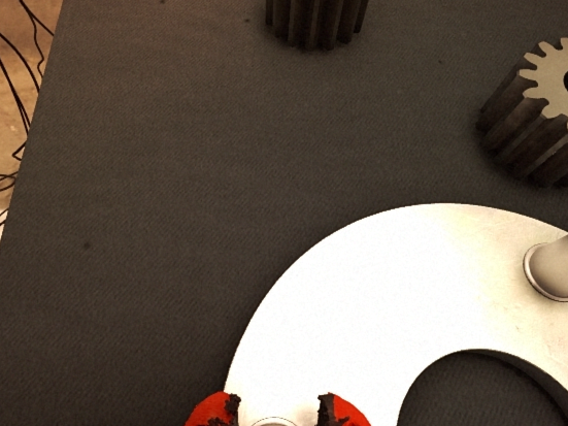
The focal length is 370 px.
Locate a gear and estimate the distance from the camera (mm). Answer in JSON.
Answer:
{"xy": [552, 101], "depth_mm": 116}

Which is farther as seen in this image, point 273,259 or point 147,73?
point 147,73

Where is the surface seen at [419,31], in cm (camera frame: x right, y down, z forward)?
(5.7, -7.7, 16.4)

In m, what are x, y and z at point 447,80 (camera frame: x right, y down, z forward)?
(0.064, -0.052, 0.153)

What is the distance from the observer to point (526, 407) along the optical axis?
102 millimetres

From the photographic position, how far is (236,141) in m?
0.135

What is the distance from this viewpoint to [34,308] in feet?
0.346

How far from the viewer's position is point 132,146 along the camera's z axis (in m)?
0.132

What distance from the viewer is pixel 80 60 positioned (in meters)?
0.148

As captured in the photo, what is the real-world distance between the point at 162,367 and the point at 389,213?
8.0 centimetres

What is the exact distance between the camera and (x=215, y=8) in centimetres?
16.5

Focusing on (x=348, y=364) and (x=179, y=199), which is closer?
(x=348, y=364)

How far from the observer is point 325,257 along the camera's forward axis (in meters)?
0.109

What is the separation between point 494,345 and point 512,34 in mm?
135

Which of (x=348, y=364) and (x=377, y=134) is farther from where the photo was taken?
(x=377, y=134)

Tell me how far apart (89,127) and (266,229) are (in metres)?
0.076

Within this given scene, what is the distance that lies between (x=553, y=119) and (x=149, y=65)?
0.140 meters

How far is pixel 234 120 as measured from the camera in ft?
0.456
